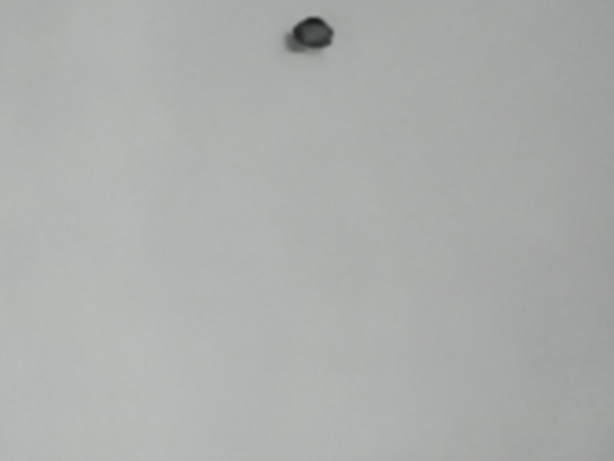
| depth at pixel (407, 442) | 10 in |
| depth to pixel (339, 134) | 10 in |
| distance from camera to pixel (484, 412) | 10 in |
| pixel (407, 442) distance from pixel (176, 341) | 1 in |
